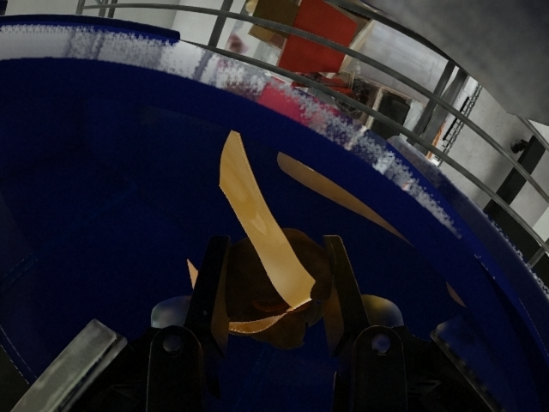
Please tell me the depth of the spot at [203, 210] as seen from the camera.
13.2 cm

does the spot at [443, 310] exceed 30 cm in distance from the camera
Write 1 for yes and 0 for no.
0

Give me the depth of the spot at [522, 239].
41.2 cm

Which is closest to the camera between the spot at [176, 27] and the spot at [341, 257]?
The spot at [341, 257]

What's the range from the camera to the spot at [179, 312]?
5.9 cm

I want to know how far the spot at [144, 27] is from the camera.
7.1 cm

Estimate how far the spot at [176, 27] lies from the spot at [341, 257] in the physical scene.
113.2 cm

